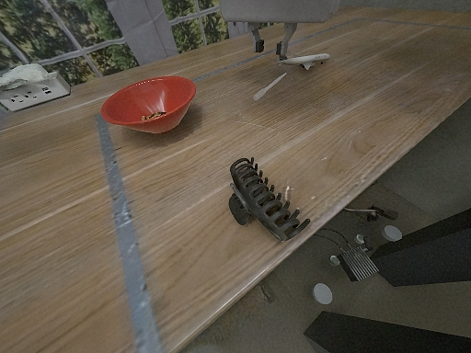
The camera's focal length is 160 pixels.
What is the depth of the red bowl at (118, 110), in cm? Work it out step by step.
Physical size ~ 15.5 cm
Opposite edges: (102, 105), (189, 105)
Apparent size = 189 - 102 = 87 px
Depth = focal length * physical size / apparent size = 160 * 15.5 / 87 = 28.5 cm
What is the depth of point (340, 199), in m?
0.193
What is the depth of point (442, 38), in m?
0.466
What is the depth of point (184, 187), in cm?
22.5
